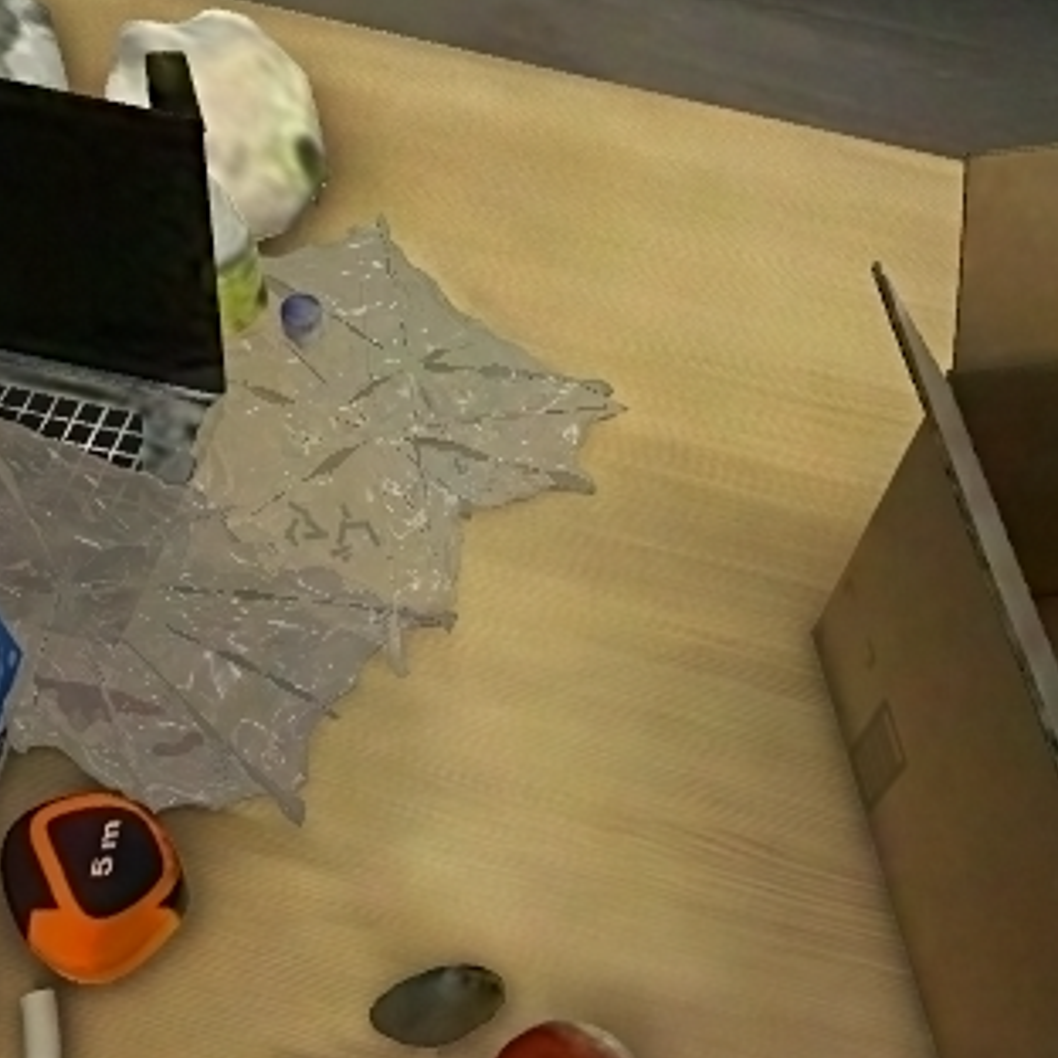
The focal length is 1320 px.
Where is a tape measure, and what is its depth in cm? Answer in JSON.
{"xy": [103, 859], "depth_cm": 70.2}
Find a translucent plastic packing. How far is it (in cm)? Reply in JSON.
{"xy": [113, 601], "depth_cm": 79.1}
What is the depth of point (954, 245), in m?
1.027
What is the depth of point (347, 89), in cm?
107.6
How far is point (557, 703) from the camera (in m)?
0.807
